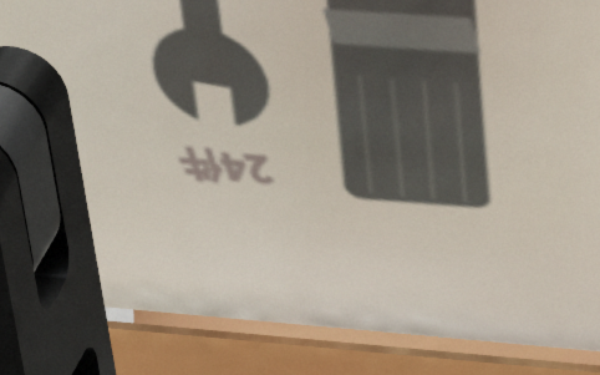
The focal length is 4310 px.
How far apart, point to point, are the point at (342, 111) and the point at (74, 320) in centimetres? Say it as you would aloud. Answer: twenty-four centimetres
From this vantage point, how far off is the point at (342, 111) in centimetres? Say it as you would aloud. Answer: seventy-one centimetres
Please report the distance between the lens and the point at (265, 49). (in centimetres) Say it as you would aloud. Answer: seventy centimetres
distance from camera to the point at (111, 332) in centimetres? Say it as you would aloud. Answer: seventy-five centimetres
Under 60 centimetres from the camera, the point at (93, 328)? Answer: yep
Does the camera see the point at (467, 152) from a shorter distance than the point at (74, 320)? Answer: nope
